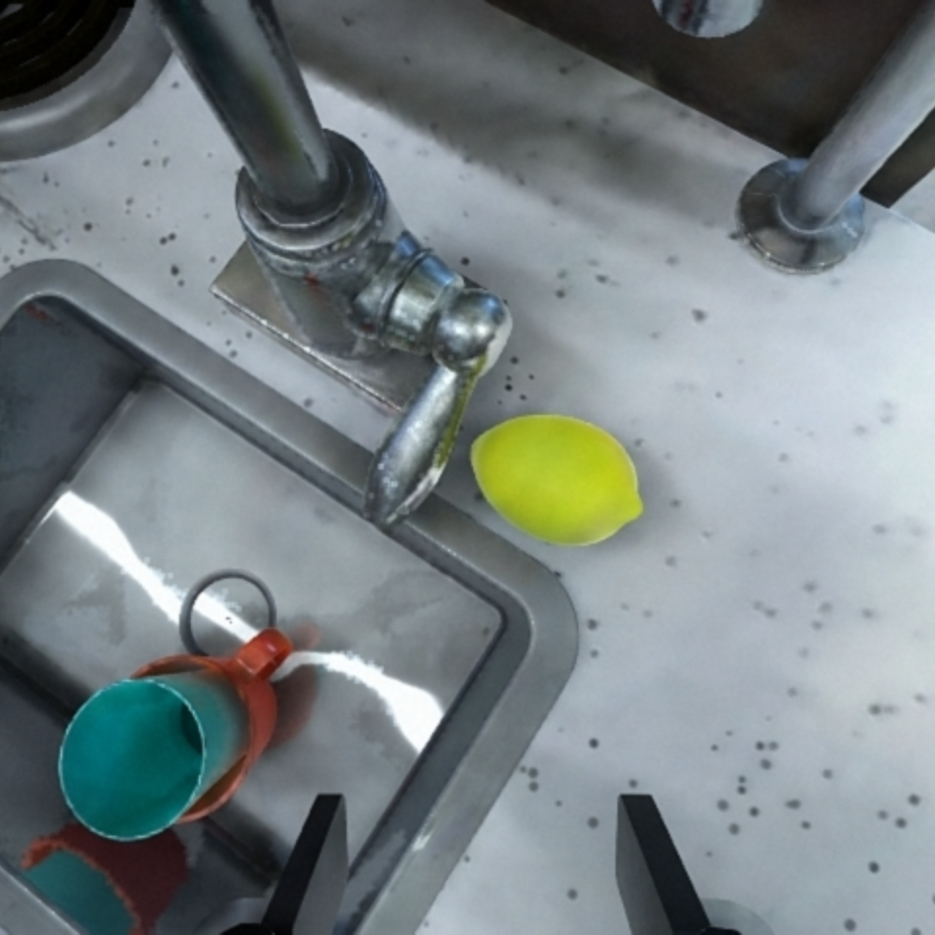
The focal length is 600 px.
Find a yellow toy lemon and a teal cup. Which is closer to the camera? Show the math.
Yellow toy lemon: pixel (538, 474), depth ≈ 17.3 cm
Teal cup: pixel (150, 743), depth ≈ 23.6 cm
Depths: 17.3 < 23.6
Answer: yellow toy lemon
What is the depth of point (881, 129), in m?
0.16
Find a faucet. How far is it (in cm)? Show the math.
Position in the image: (269, 82)
Endpoints: (214, 115), (297, 64)
Size in pixels = √((297 − 214)² + (115 − 64)²) = 97 px
Actual size ≈ 1.8 cm
Distance = focal length × actual size / size in pixels = 600 × 1.8 / 97 = 11.1 cm
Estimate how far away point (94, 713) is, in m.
0.20
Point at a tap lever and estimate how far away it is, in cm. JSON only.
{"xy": [400, 474], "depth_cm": 17.2}
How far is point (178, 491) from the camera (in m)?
0.28
